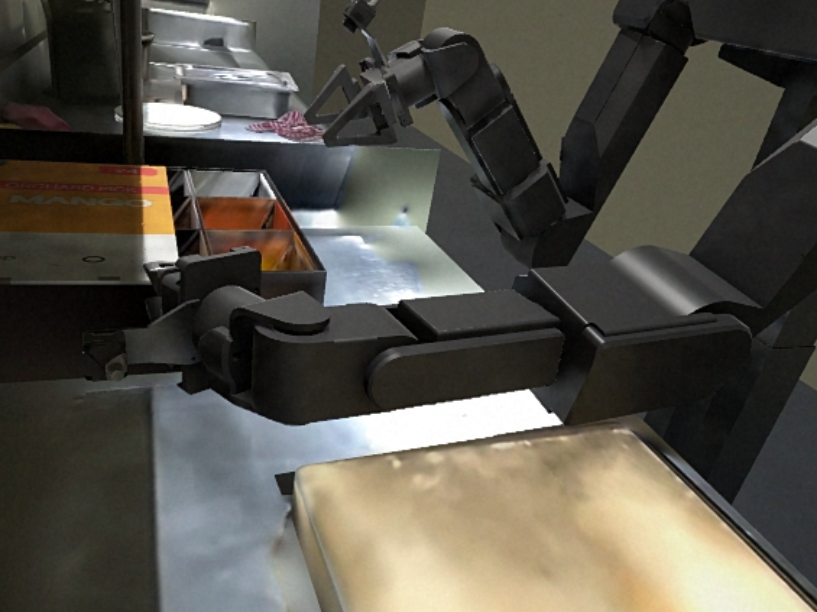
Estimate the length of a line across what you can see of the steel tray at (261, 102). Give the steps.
True size ≈ 27.1 cm
Opposite edges: (182, 96), (289, 107)
Size in pixels = √((289 - 182)² + (107 - 96)²) = 108 px
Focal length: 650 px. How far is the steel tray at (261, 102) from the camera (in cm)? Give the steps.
Distance from the camera = focal length · true size / size in pixels = 650 · 27.1 / 108 = 163.1 cm
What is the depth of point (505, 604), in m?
0.387
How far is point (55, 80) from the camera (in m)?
1.554
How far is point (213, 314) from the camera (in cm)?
44.3
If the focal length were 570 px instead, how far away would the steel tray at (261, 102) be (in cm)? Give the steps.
Distance from the camera = focal length · true size / size in pixels = 570 · 27.1 / 108 = 143.0 cm
